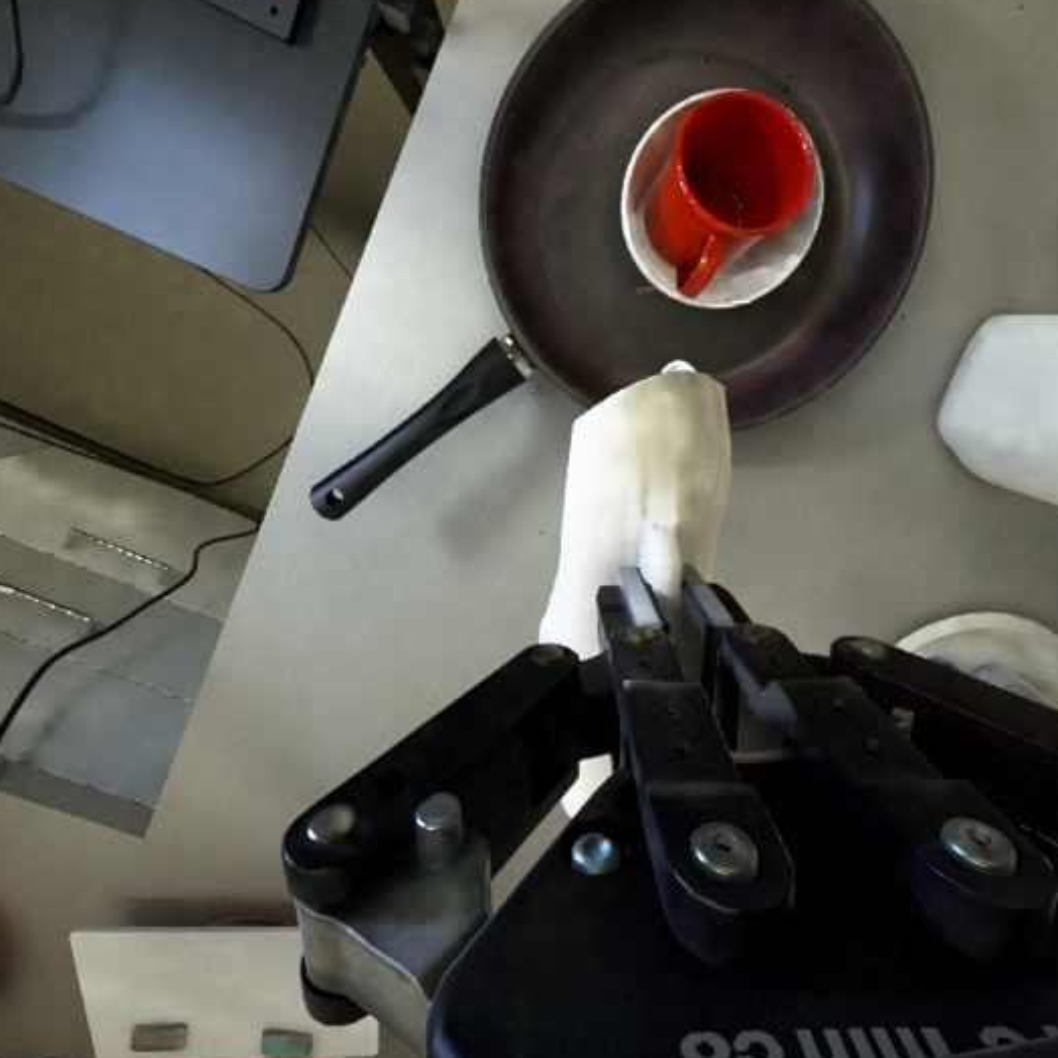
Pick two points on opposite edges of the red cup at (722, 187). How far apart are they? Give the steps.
True size ≈ 8.0 cm
Edge pixels: (678, 131), (761, 236)
Apparent size = √((761 − 678)² + (236 − 131)²) = 134 px
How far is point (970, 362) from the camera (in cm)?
49.2
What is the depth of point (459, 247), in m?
0.475
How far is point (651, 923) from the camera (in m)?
0.063
